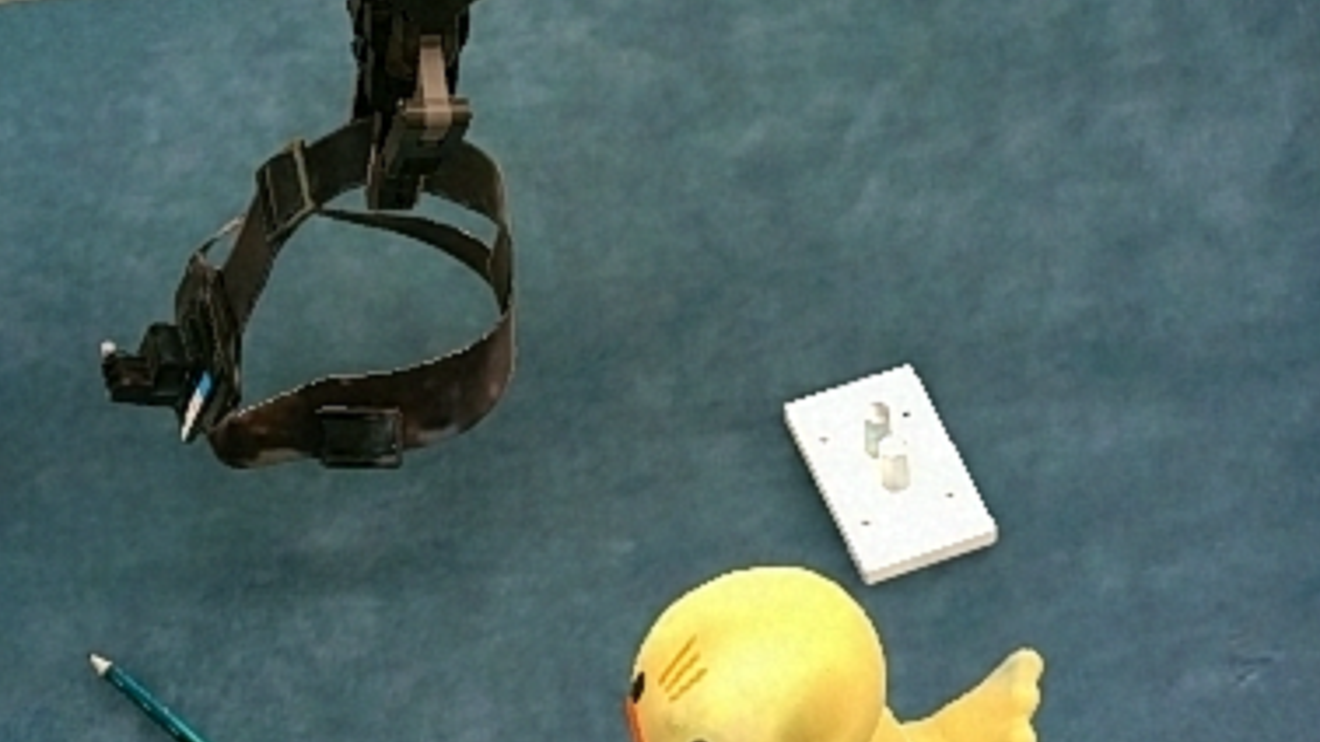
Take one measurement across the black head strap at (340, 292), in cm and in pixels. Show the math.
True size ≈ 14.9 cm
Edges: (175, 292), (513, 292)
Size in pixels = 513 − 175 = 338 px
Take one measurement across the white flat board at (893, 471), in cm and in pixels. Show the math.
True size ≈ 6.3 cm
Edges: (826, 505), (952, 442)
Size in pixels = √((952 − 826)² + (505 − 442)²) = 141 px
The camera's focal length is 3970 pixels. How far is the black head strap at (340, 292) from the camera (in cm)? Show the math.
Depth = focal length × true size ÷ size in pixels = 3970 × 14.9 ÷ 338 = 175.0 cm
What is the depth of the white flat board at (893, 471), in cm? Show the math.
Depth = focal length × true size ÷ size in pixels = 3970 × 6.3 ÷ 141 = 177.4 cm
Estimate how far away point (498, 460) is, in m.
1.765
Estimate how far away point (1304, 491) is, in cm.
170.5
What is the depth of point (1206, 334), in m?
1.768
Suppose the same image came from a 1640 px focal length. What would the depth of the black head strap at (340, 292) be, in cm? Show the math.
Depth = focal length × true size ÷ size in pixels = 1640 × 14.9 ÷ 338 = 72.3 cm
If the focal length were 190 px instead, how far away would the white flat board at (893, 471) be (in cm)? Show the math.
Depth = focal length × true size ÷ size in pixels = 190 × 6.3 ÷ 141 = 8.5 cm
